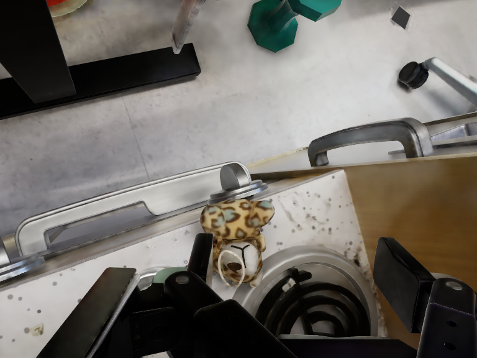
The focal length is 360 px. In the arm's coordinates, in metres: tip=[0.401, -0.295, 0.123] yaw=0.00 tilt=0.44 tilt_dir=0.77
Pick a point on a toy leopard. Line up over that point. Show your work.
Toy leopard: pixel (235, 223)
Spot straight below the gripper: (237, 228)
Gap right in the image ≈ -0.001 m
Gap up in the image ≈ 0.003 m
Image right, in the arm's axes = (cos(yaw), sin(yaw)) = (cos(0.00), sin(0.00)) = (1.000, 0.000)
Image up, in the arm's axes = (-sin(yaw), cos(yaw)) = (0.000, 1.000)
Move = gap right × image right + gap up × image up = -0.001 × (1.000, 0.000) + 0.003 × (0.000, 1.000) = (-0.001, 0.003) m
New position = tip + move = (0.401, -0.295) + (-0.001, 0.003) = (0.400, -0.292) m
Length of the move = √((-0.001)² + 0.003²) = 0.003 m
Lined up to begin with (within 0.02 m)? 0.003 < 0.02, so yes
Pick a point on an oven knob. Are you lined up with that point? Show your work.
Oven knob: pixel (239, 181)
Spot straight below the gripper: (237, 228)
Gap right in the image ≈ 0.023 m
Gap up in the image ≈ 0.032 m
Image right, in the arm's axes = (cos(yaw), sin(yaw)) = (cos(0.00), sin(0.00)) = (1.000, 0.000)
Image up, in the arm's axes = (-sin(yaw), cos(yaw)) = (0.000, 1.000)
Move = gap right × image right + gap up × image up = 0.023 × (1.000, 0.000) + 0.032 × (0.000, 1.000) = (0.023, 0.032) m
New position = tip + move = (0.401, -0.295) + (0.023, 0.032) = (0.424, -0.263) m
Length of the move = √(0.023² + 0.032²) = 0.039 m
Lined up (within 0.02 m)? 0.039 ≥ 0.02, so no
